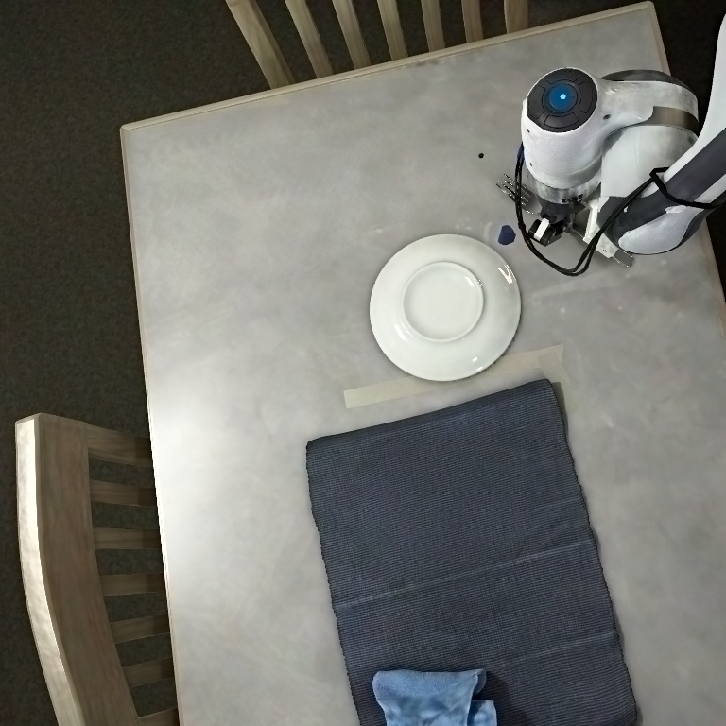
Query: What's the distance to the chair at (64,499) from the camera position? (Unit: m) A rough figure will do.
Result: 1.4
Query: how far away is point (682,351) from the camera in this shot
(Unit: m) A rough figure will do.
Result: 1.4
Query: If I drew a straight line from point (416,25) to the white plate at (457,292), how long would it be? (Unit: m) A rough figure will do.
Result: 1.1
Query: camera to the white plate at (457,292) distance pls
(Unit: m) A rough figure will do.
Result: 1.5
Query: Find the distance between point (682,351) and the chair at (64,499). (Unit: m) A rough figure will do.
Result: 0.8
Query: How far would I have to move to get from point (344,648) to point (596,562) in a straight line? (Unit: m) A rough figure will do.
Result: 0.3
